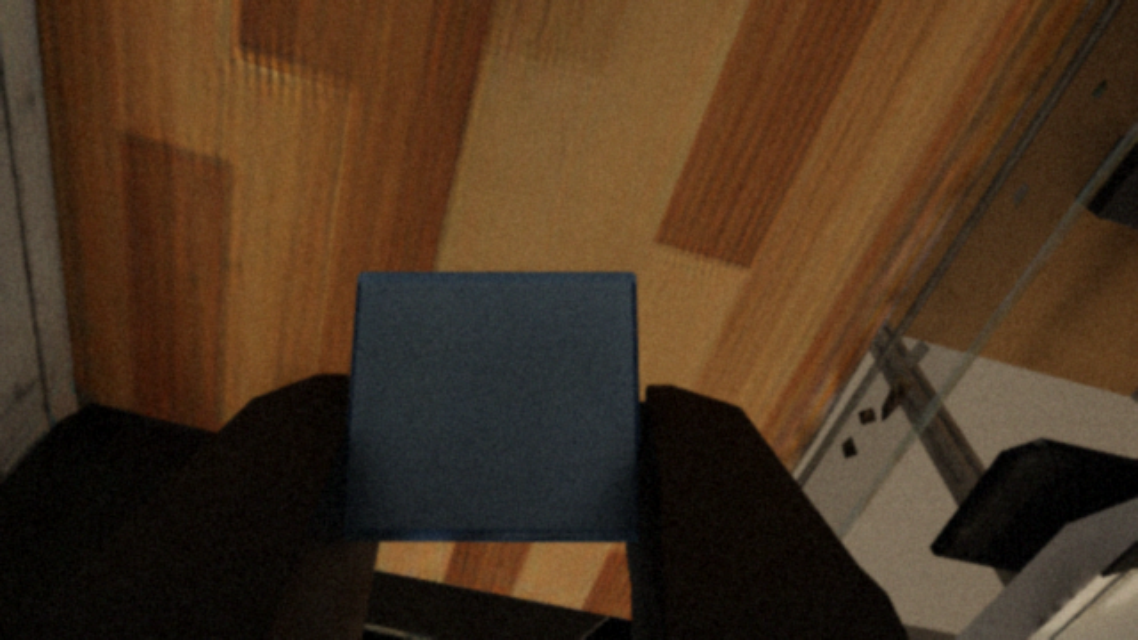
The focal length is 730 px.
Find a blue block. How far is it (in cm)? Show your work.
Pixel: (552, 361)
Edges: (348, 407), (639, 407)
Size in the image = 639 - 348 = 291 px
Real size ≈ 2.9 cm
Distance = focal length * real size / size in the image = 730 * 2.9 / 291 = 7.3 cm
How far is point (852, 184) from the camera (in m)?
0.20
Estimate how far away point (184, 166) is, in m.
0.20
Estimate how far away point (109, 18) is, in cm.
18.0
